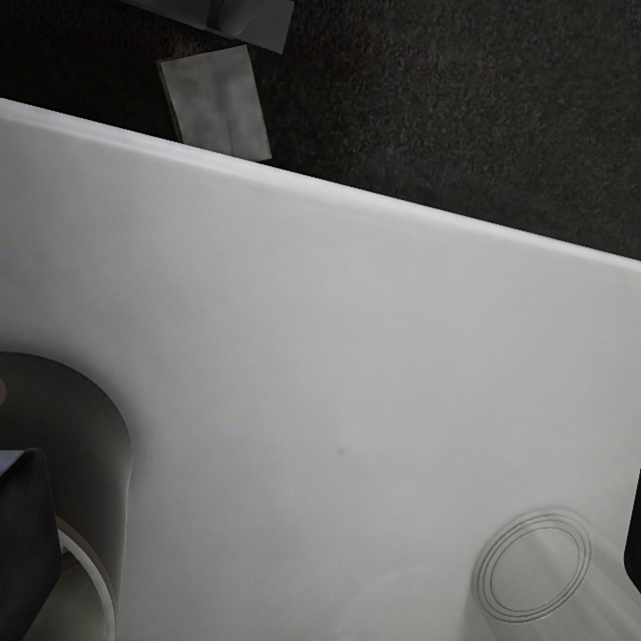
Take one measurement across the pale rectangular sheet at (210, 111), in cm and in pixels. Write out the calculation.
Real size ≈ 15.1 cm
Endpoints: (177, 119), (259, 100)
Size in the image = √((259 - 177)² + (119 - 100)²) = 84 px
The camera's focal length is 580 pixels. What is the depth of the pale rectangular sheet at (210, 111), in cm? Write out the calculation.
Distance = focal length · real size / size in the image = 580 · 15.1 / 84 = 104.3 cm
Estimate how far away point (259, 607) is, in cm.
26.9
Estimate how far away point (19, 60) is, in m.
0.939
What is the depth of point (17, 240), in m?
0.198
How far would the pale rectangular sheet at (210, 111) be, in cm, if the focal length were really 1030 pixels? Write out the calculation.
Distance = focal length · real size / size in the image = 1030 · 15.1 / 84 = 185.2 cm
